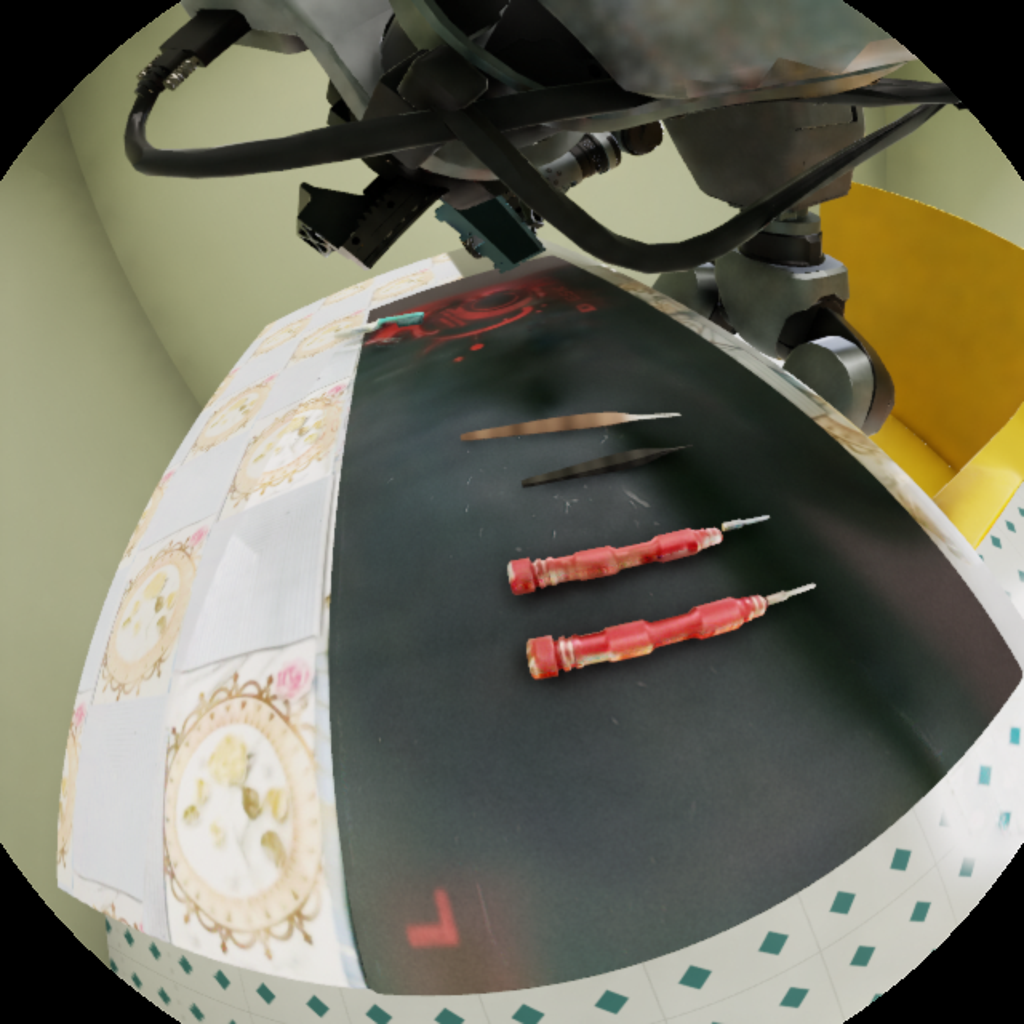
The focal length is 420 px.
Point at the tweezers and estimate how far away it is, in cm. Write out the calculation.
Position in the image: (652, 455)
Edge pixels: (521, 483), (692, 445)
Span in pixels = √((692 − 521)² + (483 − 445)²) = 175 px
Physical span ≈ 9.6 cm
Depth = focal length × physical span / span in pixels = 420 × 9.6 / 175 = 23.0 cm
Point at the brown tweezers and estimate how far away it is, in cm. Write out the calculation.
Position in the image: (604, 418)
Edge pixels: (462, 433), (651, 414)
Span in pixels = √((651 − 462)² + (433 − 414)²) = 190 px
Physical span ≈ 11.9 cm
Depth = focal length × physical span / span in pixels = 420 × 11.9 / 190 = 26.3 cm
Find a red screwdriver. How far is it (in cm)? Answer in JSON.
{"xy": [556, 653], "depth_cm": 14.7}
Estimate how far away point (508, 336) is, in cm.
36.5
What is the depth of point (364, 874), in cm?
10.7
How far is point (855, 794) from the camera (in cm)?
8.7
